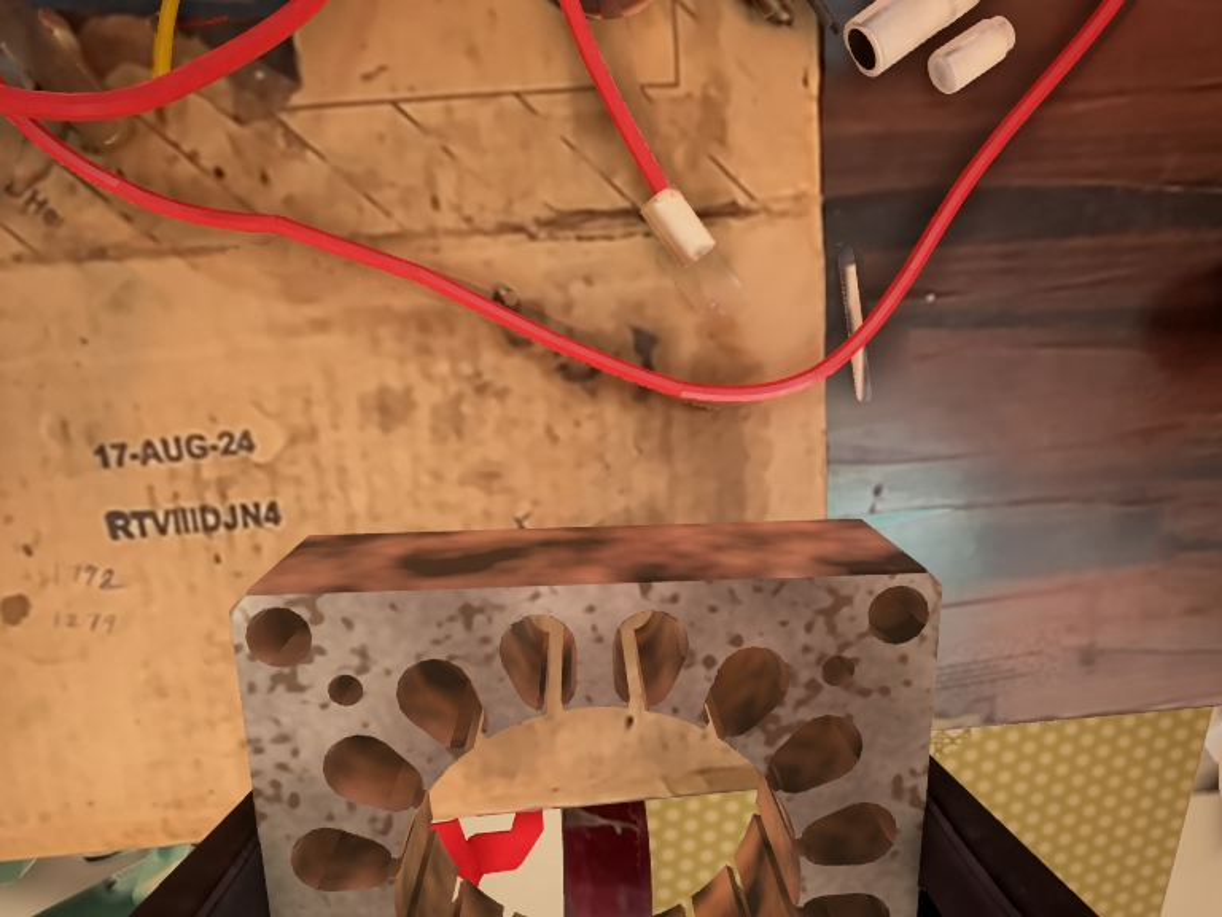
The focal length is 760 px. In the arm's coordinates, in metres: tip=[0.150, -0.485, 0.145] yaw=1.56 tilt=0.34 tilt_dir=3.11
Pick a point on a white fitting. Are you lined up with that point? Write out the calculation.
White fitting: at (974, 56)
Where the gripper would land: (582, 532)
Gap right in the image ~ 0.096 m
Gap up in the image ~ 0.119 m
Image right, in the arm's axes = (cos(yaw), sin(yaw)) = (cos(1.56), sin(1.56)) = (0.011, 1.000)
Image up, in the arm's axes = (-sin(yaw), cos(yaw)) = (-1.000, 0.011)
Move = gap right * image right + gap up * image up = 0.096 * (0.011, 1.000) + 0.119 * (-1.000, 0.011) = (-0.118, 0.097) m
Goal = tip + move = (0.150, -0.485) + (-0.118, 0.097) = (0.032, -0.388) m
Length of the move = sqrt((-0.118)**2 + 0.097**2) = 0.153 m
Lined up (within 0.02 m)? 0.153 >= 0.02, so no
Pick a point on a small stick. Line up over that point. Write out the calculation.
Small stick: at (845, 268)
Where the gripper would land: (582, 532)
Gap right in the image ~ 0.069 m
Gap up in the image ~ 0.070 m
Image right, in the arm's axes = (cos(yaw), sin(yaw)) = (cos(1.56), sin(1.56)) = (0.011, 1.000)
Image up, in the arm's axes = (-sin(yaw), cos(yaw)) = (-1.000, 0.011)
Move = gap right * image right + gap up * image up = 0.069 * (0.011, 1.000) + 0.070 * (-1.000, 0.011) = (-0.069, 0.070) m
Goal = tip + move = (0.150, -0.485) + (-0.069, 0.070) = (0.081, -0.415) m
Length of the move = sqrt((-0.069)**2 + 0.070**2) = 0.098 m
Lined up to begin with (within 0.02 m)? 0.098 >= 0.02, so no
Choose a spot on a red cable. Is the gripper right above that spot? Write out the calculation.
Red cable: at (1062, 66)
Where the gripper would land: (582, 532)
Gap right in the image ~ 0.122 m
Gap up in the image ~ 0.118 m
Image right, in the arm's axes = (cos(yaw), sin(yaw)) = (cos(1.56), sin(1.56)) = (0.011, 1.000)
Image up, in the arm's axes = (-sin(yaw), cos(yaw)) = (-1.000, 0.011)
Move = gap right * image right + gap up * image up = 0.122 * (0.011, 1.000) + 0.118 * (-1.000, 0.011) = (-0.117, 0.123) m
Goal = tip + move = (0.150, -0.485) + (-0.117, 0.123) = (0.033, -0.362) m
Length of the move = sqrt((-0.117)**2 + 0.123**2) = 0.170 m
Lined up (within 0.02 m)? 0.170 >= 0.02, so no
